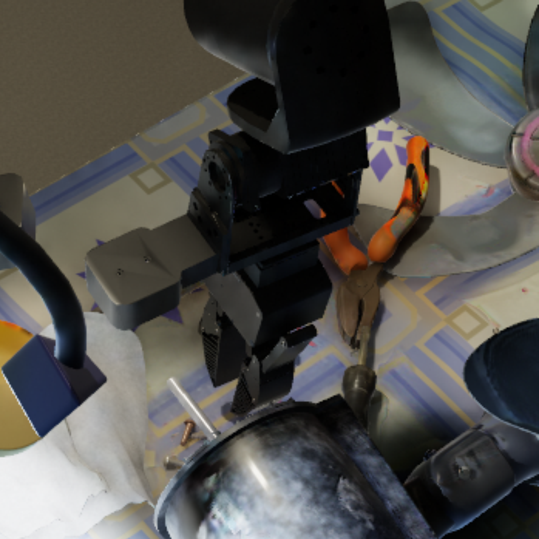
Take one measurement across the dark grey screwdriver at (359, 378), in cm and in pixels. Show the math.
Real span ≈ 2.3 cm
Edge pixels: (342, 376), (376, 381)
Span in pixels = √((376 - 342)² + (381 - 376)²) = 34 px
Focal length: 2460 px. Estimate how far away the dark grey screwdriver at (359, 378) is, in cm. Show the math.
Distance from the camera = focal length × real span / span in pixels = 2460 × 2.3 / 34 = 166.4 cm
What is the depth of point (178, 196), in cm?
181.2
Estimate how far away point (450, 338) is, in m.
1.75
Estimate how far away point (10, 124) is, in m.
2.79
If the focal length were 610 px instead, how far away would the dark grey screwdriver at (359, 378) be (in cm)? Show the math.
Distance from the camera = focal length × real span / span in pixels = 610 × 2.3 / 34 = 41.3 cm
